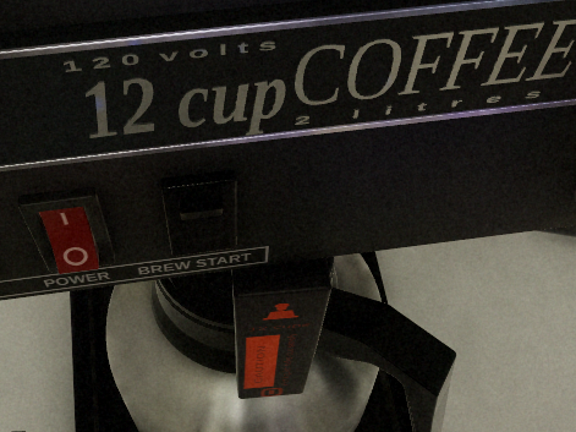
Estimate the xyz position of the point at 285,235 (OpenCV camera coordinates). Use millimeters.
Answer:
(-1, 5, 183)

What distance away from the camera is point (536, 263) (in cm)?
58.5

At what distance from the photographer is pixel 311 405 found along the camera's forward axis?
0.40m

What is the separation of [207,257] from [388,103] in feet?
0.22

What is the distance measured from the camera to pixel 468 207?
18.7 centimetres

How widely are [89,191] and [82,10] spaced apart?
48mm

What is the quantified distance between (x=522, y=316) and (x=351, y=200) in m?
0.43

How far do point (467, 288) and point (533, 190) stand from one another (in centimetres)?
39.8

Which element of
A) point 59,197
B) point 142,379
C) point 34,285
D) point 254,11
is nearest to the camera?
point 254,11

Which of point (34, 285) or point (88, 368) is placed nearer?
point (34, 285)

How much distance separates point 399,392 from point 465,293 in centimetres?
11.0

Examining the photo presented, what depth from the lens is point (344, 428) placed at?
0.44m

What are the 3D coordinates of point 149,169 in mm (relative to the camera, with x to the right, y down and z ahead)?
(-27, -9, 149)

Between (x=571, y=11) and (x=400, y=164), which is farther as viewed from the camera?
(x=400, y=164)

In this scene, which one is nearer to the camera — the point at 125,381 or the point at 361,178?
the point at 361,178

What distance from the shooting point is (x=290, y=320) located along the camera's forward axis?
0.21 m

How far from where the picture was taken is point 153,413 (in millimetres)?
403

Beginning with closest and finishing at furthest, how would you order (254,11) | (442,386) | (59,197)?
1. (254,11)
2. (59,197)
3. (442,386)

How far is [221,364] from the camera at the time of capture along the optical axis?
386 millimetres

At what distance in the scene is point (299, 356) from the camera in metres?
0.23

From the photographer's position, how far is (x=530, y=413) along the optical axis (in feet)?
1.73

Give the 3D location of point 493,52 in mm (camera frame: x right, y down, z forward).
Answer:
(35, -28, 130)

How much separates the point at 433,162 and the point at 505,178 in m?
0.02
